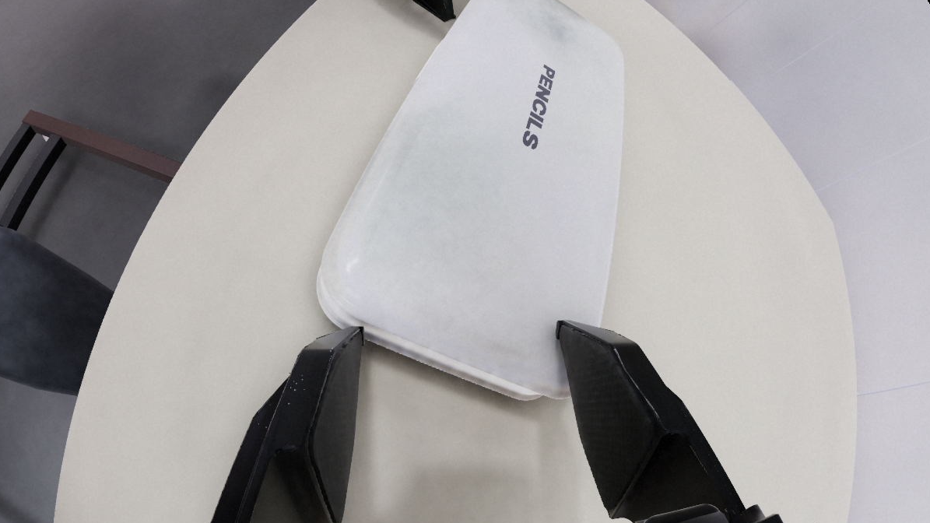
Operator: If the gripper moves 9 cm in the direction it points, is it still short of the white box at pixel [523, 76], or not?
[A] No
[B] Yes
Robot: A
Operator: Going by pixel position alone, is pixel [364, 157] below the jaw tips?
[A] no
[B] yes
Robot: A
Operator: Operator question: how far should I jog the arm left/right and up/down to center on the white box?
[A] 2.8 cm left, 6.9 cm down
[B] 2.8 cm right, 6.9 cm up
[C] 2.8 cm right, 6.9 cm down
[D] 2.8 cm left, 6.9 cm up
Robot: B
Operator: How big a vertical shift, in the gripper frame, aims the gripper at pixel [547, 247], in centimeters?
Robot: 1.7 cm up
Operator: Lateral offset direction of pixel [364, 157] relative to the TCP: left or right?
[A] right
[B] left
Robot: B
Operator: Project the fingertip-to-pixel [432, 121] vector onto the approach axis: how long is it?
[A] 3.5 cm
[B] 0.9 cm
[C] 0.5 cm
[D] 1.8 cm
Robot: A
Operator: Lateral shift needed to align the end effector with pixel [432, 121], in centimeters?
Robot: 0.7 cm left
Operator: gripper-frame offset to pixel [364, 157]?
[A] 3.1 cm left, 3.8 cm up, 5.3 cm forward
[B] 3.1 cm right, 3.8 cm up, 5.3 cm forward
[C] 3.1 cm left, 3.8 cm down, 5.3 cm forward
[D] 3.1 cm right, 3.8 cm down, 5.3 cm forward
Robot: A
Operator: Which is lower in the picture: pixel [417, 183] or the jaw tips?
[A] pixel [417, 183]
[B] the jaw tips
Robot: B
